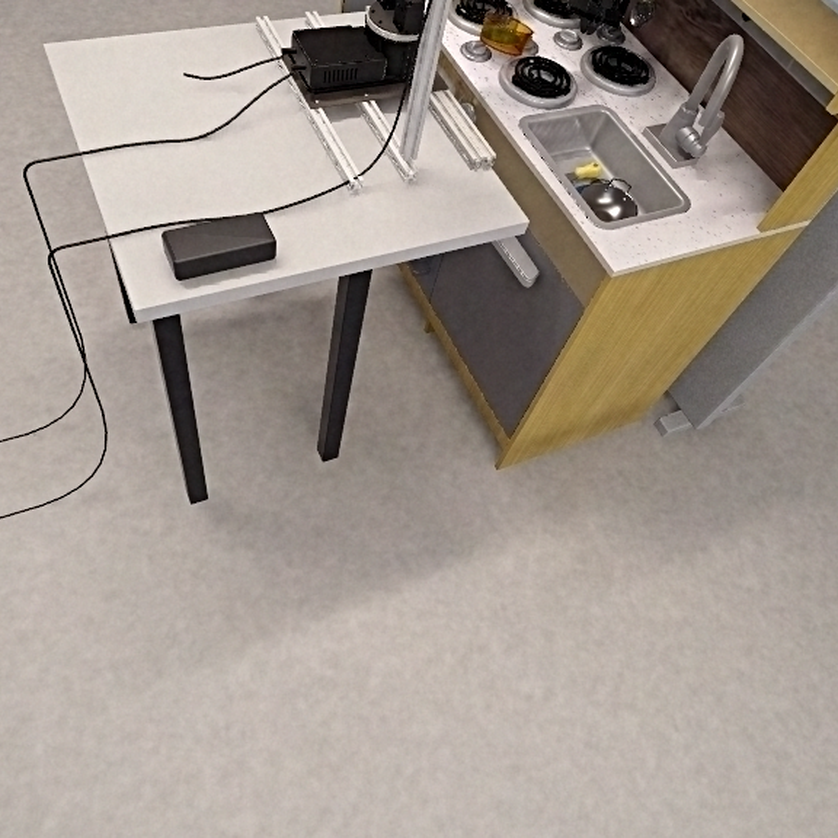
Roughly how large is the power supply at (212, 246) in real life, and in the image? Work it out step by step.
Physical span ≈ 13.3 cm
Edges: (166, 257), (273, 233)
Span in the image = √((273 − 166)² + (257 − 233)²) = 110 px
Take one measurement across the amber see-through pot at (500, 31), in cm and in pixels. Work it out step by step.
Physical span ≈ 8.0 cm
Edges: (483, 23), (526, 44)
Span in the image = √((526 − 483)² + (44 − 23)²) = 48 px
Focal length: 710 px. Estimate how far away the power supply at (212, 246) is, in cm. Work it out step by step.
Depth = focal length × physical span / span in the image = 710 × 13.3 / 110 = 85.8 cm
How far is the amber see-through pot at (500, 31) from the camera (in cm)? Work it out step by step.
Depth = focal length × physical span / span in the image = 710 × 8.0 / 48 = 118.3 cm
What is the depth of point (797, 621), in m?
1.422
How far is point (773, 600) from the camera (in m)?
1.439
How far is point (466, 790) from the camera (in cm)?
117.5
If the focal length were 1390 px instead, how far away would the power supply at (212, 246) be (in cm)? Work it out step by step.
Depth = focal length × physical span / span in the image = 1390 × 13.3 / 110 = 168.1 cm
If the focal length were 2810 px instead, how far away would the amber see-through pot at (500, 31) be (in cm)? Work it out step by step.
Depth = focal length × physical span / span in the image = 2810 × 8.0 / 48 = 468.3 cm
